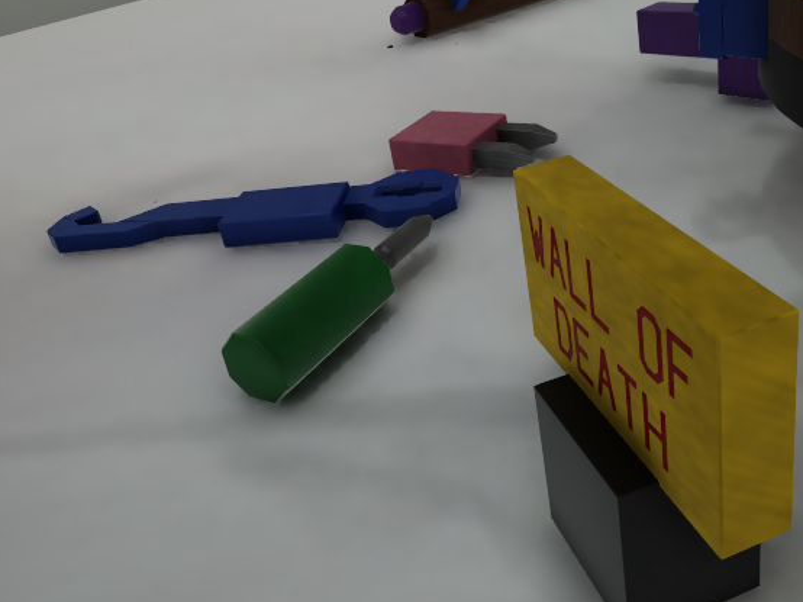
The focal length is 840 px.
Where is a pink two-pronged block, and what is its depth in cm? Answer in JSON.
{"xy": [467, 145], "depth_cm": 27.6}
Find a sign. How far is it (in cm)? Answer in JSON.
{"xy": [660, 467], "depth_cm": 10.7}
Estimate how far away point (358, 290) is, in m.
0.20
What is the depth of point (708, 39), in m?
0.21
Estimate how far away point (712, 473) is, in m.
0.09
